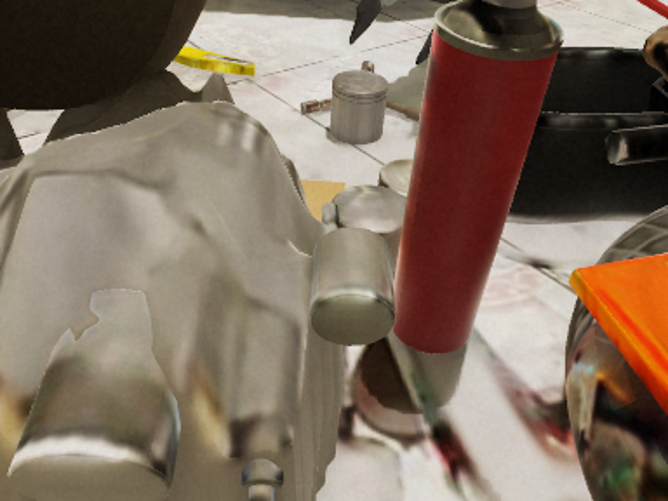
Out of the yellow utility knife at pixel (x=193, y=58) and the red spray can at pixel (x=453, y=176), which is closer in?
red spray can
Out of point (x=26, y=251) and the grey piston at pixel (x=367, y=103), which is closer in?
point (x=26, y=251)
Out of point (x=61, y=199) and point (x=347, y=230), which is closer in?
point (x=61, y=199)
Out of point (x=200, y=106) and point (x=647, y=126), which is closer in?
point (x=200, y=106)
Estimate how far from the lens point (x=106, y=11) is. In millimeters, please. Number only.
267
